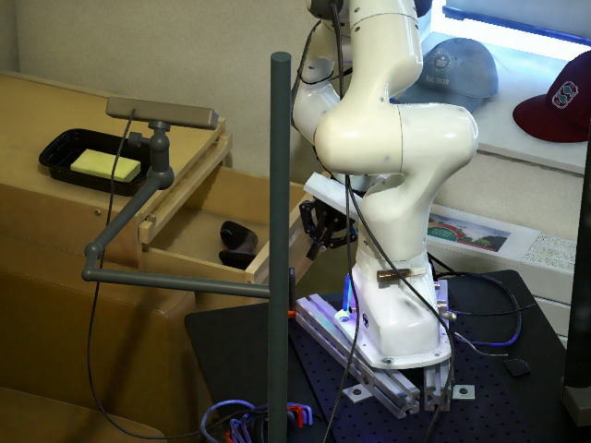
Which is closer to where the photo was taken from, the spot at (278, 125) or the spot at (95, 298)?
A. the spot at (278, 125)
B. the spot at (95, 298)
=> A. the spot at (278, 125)
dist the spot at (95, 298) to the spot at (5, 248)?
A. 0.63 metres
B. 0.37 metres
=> A. 0.63 metres
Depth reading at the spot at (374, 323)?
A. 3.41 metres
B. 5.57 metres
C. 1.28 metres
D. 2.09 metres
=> A. 3.41 metres
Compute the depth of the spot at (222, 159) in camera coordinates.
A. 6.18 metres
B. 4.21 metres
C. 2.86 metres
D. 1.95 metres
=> B. 4.21 metres
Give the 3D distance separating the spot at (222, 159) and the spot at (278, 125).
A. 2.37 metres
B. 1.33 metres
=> B. 1.33 metres
